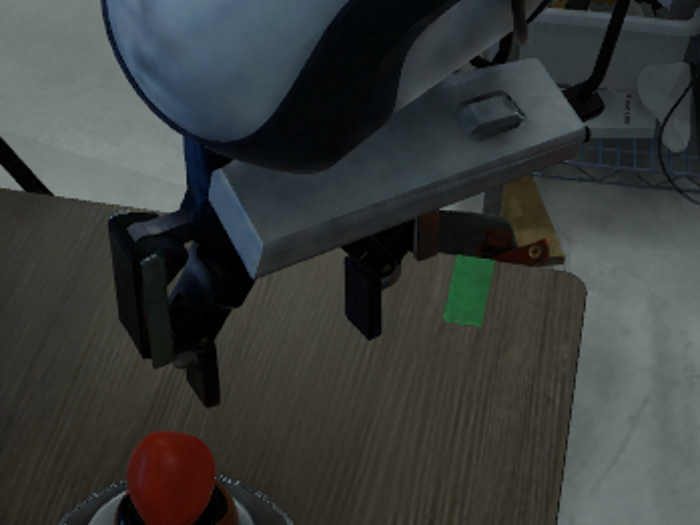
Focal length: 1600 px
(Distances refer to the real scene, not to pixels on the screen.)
What's the distance between the spot at [265, 73] and the spot at [163, 45]? Tell me briefly.
Around 3.2 cm.
Please tell me the depth of the spot at [85, 45] as seen from the camera. Tell me briefly.
Close to 238.9 cm.
Report the depth value at the spot at [265, 73]. Tell me briefly.
Close to 41.3 cm.
how far apart the spot at [85, 45] and the spot at [155, 423]
Tell me briefly.
Around 159.7 cm.
camera to the spot at [636, 287] distance pls
Tell me briefly.
About 201.5 cm.
How far does the spot at [163, 45] lie from the point of view of this shot? Answer in a sentence.
The camera is 42.5 cm from the spot at [163, 45].
Distance of the spot at [586, 389] from the lens? Tell me briefly.
Maybe 188.0 cm.
does the spot at [155, 423] sit further than 130 cm away from the lens
Return a boolean.
false
